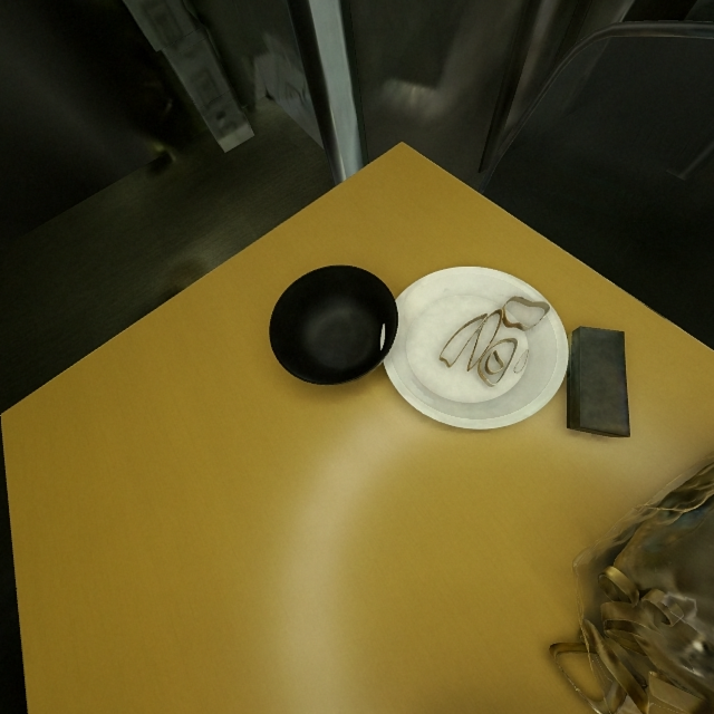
The vector from the dark grey block at column 591, row 409 to the black bowl at column 314, row 349 has a length of 35.0 centimeters.
The vector from the spot at column 141, row 373 to the thin curved band at column 520, row 300 has a length of 60.6 centimeters.
The vector from the spot at column 252, row 304 to the spot at column 447, row 213 has a length of 37.3 centimeters.
The vector from the spot at column 447, row 544 to the spot at column 237, row 469 has a length of 28.4 centimeters.
The vector from the spot at column 426, row 652 to the spot at column 537, row 667 has a length of 10.3 centimeters.
The distance between the lens and the spot at column 447, row 213 is 45.4 centimeters.
